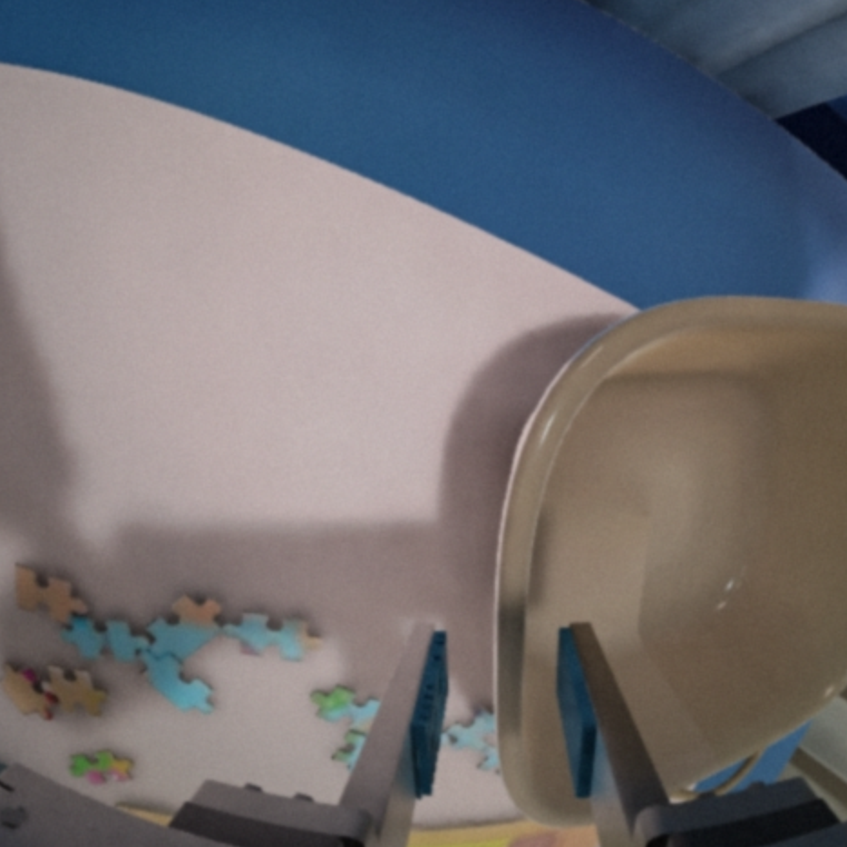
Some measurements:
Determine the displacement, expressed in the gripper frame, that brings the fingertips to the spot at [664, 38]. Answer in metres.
0.091 meters to the right, 0.264 meters up, 0.116 meters forward.

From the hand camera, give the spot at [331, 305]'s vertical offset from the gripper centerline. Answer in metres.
0.103 meters up.

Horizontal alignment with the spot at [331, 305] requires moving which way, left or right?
Left.

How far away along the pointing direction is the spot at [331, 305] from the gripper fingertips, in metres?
0.053 meters.

